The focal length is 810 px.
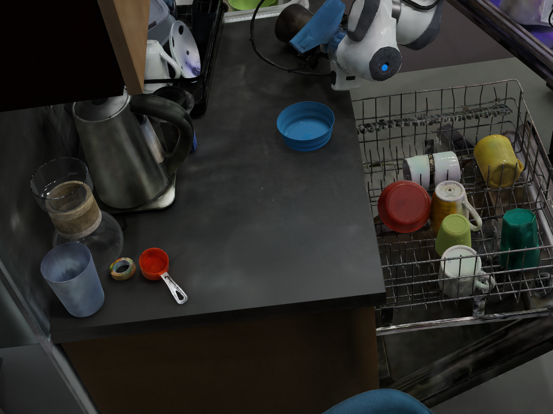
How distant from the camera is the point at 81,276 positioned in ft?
4.499

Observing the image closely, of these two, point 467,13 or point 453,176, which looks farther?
point 467,13

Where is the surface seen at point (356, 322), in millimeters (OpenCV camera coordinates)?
(149, 216, 1514)

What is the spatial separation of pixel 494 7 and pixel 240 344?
3.648 ft

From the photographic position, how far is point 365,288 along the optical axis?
1424 mm

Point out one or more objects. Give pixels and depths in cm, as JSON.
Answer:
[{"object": "dishwasher dish rack", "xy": [470, 114], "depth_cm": 189.1}, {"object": "glass coffee carafe", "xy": [49, 183], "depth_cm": 144.9}, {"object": "blue cup", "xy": [74, 291], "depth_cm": 138.7}, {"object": "cabinet door", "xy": [129, 40], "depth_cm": 101.4}, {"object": "blue bowl", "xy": [310, 122], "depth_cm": 172.9}, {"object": "red bowl", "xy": [399, 202], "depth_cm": 176.0}]

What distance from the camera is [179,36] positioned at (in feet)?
5.957

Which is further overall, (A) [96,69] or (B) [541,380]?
(B) [541,380]

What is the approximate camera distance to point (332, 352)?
62.48 inches

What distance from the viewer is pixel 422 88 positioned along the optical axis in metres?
3.070

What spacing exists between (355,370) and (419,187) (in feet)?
1.389

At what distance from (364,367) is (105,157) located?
664mm

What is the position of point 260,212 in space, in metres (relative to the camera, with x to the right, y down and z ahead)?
(-0.032, 0.010, 1.576)

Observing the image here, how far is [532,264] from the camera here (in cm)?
169.9

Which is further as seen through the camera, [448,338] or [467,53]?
[467,53]

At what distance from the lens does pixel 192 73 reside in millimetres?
1834

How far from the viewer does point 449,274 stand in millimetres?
1632

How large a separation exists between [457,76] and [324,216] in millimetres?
1737
